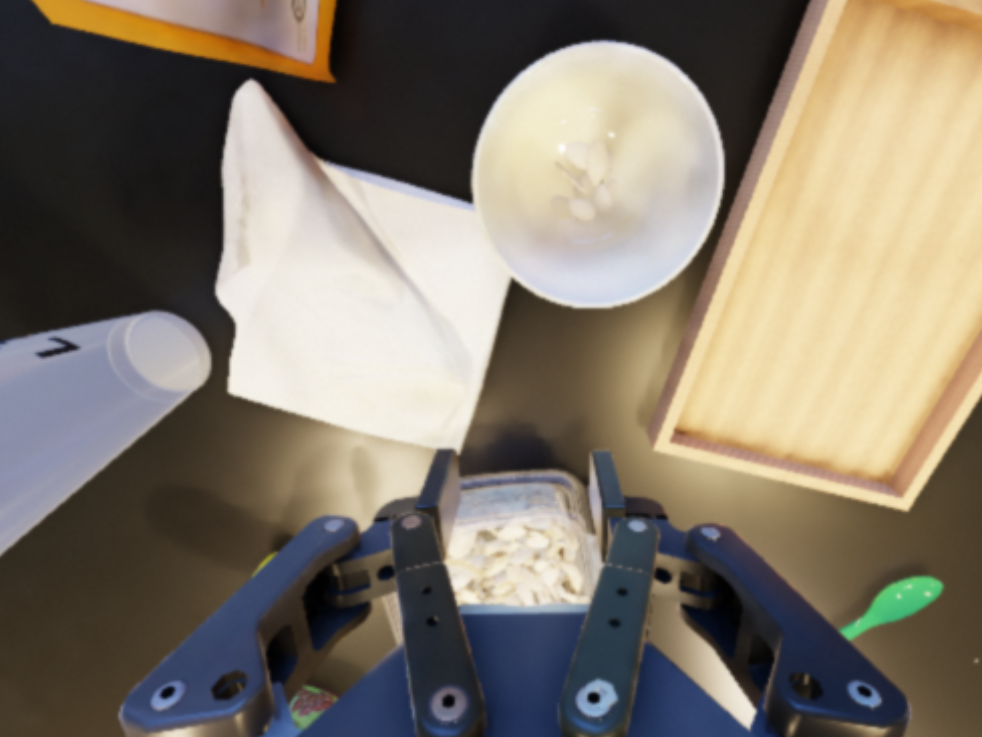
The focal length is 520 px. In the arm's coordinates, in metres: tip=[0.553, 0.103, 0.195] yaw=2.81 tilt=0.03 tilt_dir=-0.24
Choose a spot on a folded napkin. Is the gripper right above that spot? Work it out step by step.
Folded napkin: pixel (367, 317)
Going straight down, the gripper lands at: (534, 341)
Error right in the image ≈ -0.105 m
Error up in the image ≈ 0.018 m
Image right, in the arm's axes = (cos(yaw), sin(yaw)) = (cos(2.81), sin(2.81)) = (-0.946, 0.326)
Image up, in the arm's axes = (-sin(yaw), cos(yaw)) = (-0.326, -0.946)
Move = error right × image right + error up × image up = -0.105 × (-0.946, 0.326) + 0.018 × (-0.326, -0.946) = (0.093, -0.051) m
Goal = tip + move = (0.553, 0.103) + (0.093, -0.051) = (0.646, 0.052) m
Distance to move = √(0.093² + (-0.051)²) = 0.106 m
Lined up (within 0.02 m)? 0.106 ≥ 0.02, so no
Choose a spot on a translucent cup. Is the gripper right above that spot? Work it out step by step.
Translucent cup: pixel (93, 399)
Going straight down, the gripper lands at: (534, 341)
Error right in the image ≈ -0.208 m
Error up in the image ≈ 0.001 m
Image right, in the arm's axes = (cos(yaw), sin(yaw)) = (cos(2.81), sin(2.81)) = (-0.946, 0.326)
Image up, in the arm's axes = (-sin(yaw), cos(yaw)) = (-0.326, -0.946)
Move = error right × image right + error up × image up = -0.208 × (-0.946, 0.326) + 0.001 × (-0.326, -0.946) = (0.196, -0.069) m
Goal = tip + move = (0.553, 0.103) + (0.196, -0.069) = (0.749, 0.034) m
Distance to move = √(0.196² + (-0.069)²) = 0.208 m
Lined up (within 0.02 m)? 0.208 ≥ 0.02, so no
